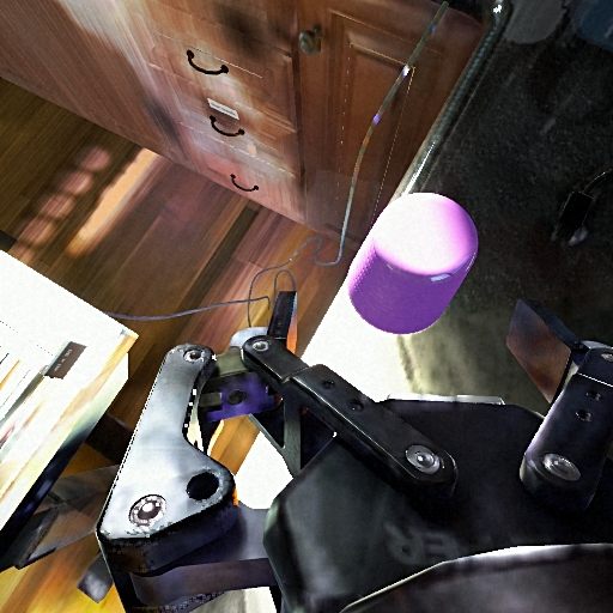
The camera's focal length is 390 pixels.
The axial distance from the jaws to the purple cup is two inches.
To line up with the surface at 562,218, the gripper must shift right.
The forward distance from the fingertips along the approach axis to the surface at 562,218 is six inches.
